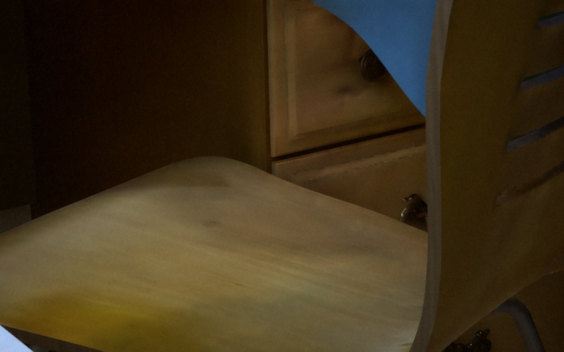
**Question:** How much distance separates the camera from point 110,88?
[A] 2.83 m
[B] 1.83 m
**Answer:** [B] 1.83 m

**Question:** What's the 3D distance point 110,88 to point 113,192?
[A] 0.36 m
[B] 0.59 m
**Answer:** [A] 0.36 m

**Question:** how far is it point 356,37 to point 216,10
[A] 0.13 m
[B] 0.06 m
[C] 0.28 m
**Answer:** [A] 0.13 m

**Question:** camera distance: point 356,37 less than point 505,269?
[A] No
[B] Yes
**Answer:** [A] No

